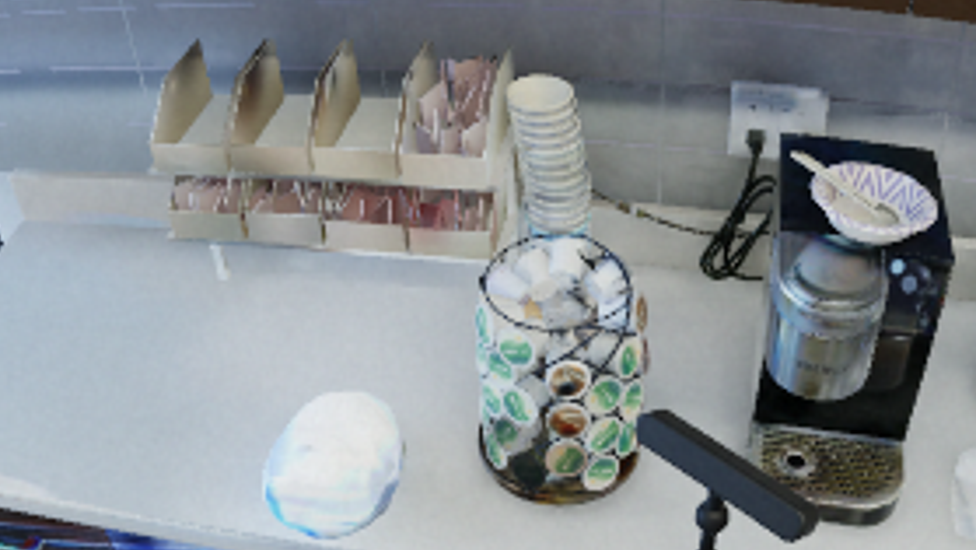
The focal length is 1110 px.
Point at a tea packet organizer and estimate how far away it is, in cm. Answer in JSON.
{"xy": [369, 145], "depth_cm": 146.9}
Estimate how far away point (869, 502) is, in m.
1.23
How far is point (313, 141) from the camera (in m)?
1.40
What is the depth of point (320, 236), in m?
1.50
